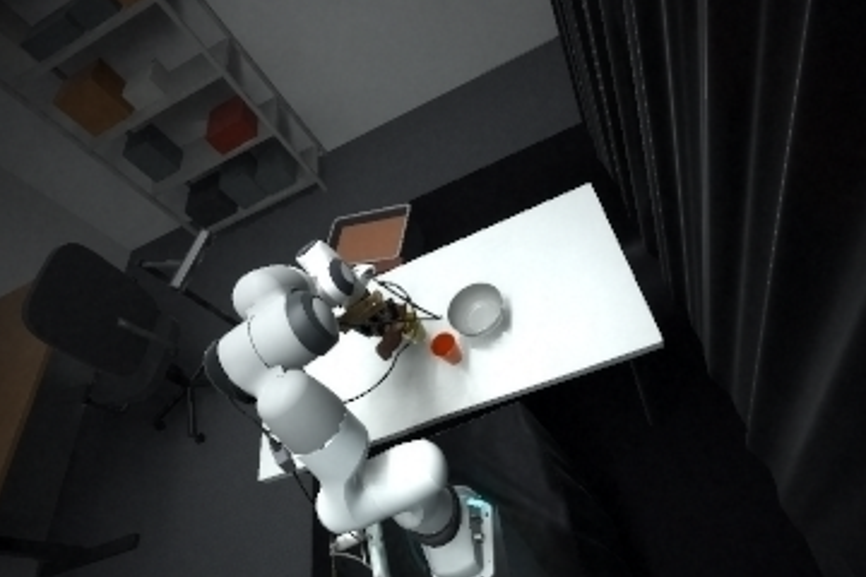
Q1. Please work out how wide the grey bowl is.
A1. About 0.6 ft.

Q2. Tell me: the grey bowl or the crate located at (410, 229), which is nearer the camera?
A2. The grey bowl.

